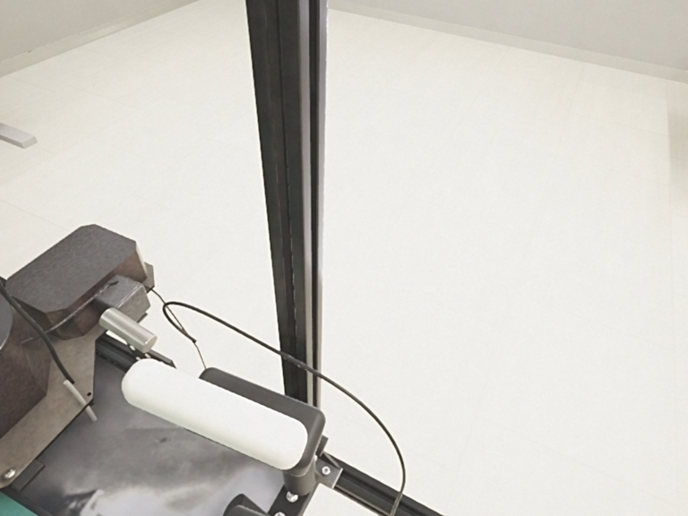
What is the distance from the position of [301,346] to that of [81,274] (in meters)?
0.314

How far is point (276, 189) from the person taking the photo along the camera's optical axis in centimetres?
19.3

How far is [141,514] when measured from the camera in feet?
1.256

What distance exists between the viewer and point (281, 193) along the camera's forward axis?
19.9 cm

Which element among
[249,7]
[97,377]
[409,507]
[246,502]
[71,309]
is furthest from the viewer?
[97,377]

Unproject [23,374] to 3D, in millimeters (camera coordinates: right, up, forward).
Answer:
(-273, -100, 389)

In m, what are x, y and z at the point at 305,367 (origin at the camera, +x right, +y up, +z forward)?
(-0.022, -0.063, 0.261)

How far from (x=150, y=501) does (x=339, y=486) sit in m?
0.162

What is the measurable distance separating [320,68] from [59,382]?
0.413 meters

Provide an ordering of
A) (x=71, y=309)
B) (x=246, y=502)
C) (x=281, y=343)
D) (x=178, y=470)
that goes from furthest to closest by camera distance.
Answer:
(x=71, y=309)
(x=178, y=470)
(x=246, y=502)
(x=281, y=343)

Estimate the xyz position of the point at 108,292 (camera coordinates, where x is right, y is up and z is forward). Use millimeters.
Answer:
(-236, -35, 459)

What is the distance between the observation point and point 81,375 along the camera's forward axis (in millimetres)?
433

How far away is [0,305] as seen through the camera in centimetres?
39.5

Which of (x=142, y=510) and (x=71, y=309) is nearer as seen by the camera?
(x=142, y=510)

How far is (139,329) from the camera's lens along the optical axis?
0.265 m

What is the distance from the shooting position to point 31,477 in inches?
14.54

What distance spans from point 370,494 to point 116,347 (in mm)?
297

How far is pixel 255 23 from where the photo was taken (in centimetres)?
14.8

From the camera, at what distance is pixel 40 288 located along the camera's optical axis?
448 millimetres

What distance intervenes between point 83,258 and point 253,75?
1.330 feet

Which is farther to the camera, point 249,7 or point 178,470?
point 178,470

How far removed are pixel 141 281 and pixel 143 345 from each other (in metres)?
0.282
